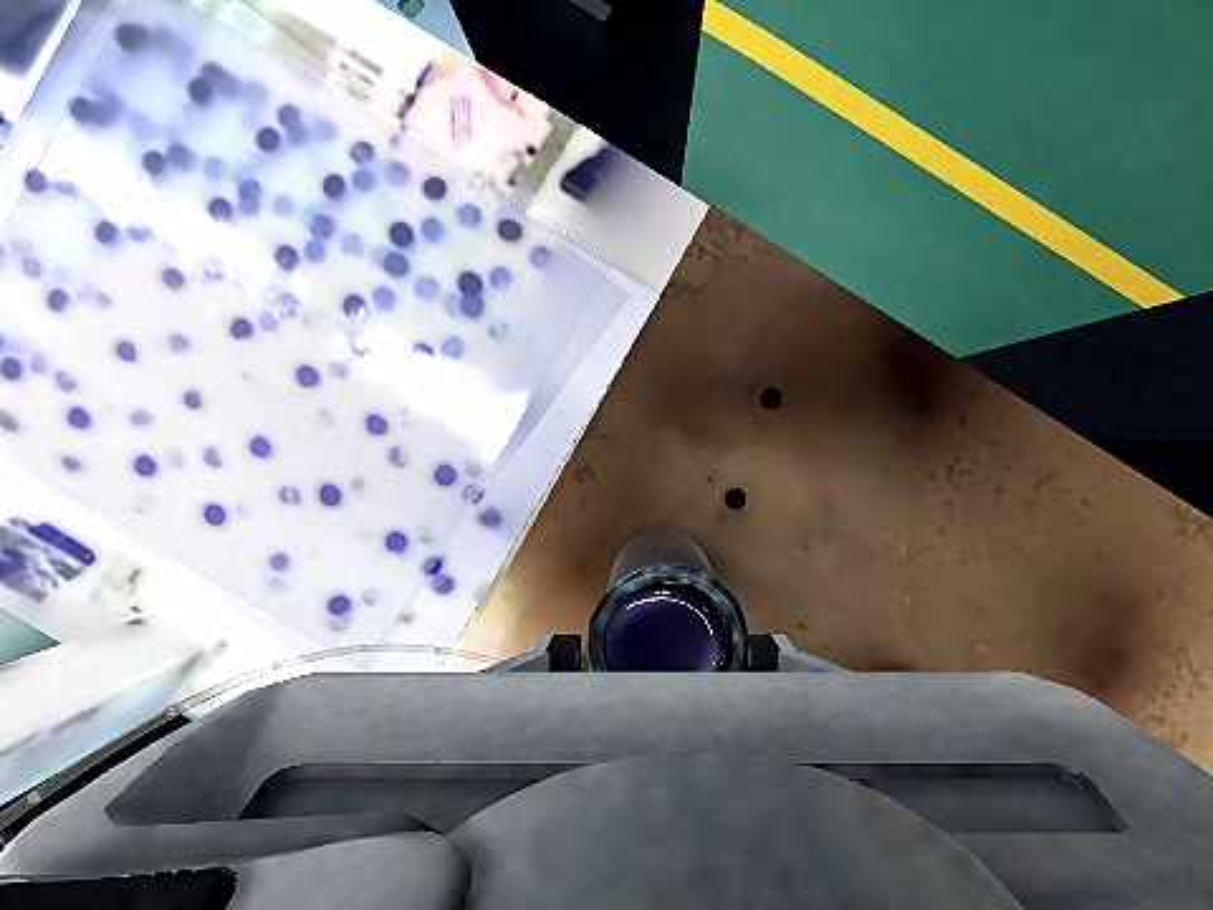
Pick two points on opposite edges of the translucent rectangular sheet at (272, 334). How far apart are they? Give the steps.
Physical size ~ 31.3 cm
Edge pixels: (25, 188), (495, 466)
Apparent size = sqrt((495 - 25)**2 + (466 - 188)**2) = 546 px
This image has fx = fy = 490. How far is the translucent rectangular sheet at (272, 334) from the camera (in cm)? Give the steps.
Depth = focal length * physical size / apparent size = 490 * 31.3 / 546 = 28.1 cm
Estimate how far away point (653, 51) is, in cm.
37.2
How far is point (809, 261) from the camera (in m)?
1.052
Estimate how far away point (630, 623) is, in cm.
19.5
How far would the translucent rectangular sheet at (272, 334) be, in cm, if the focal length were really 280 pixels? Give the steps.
Depth = focal length * physical size / apparent size = 280 * 31.3 / 546 = 16.1 cm
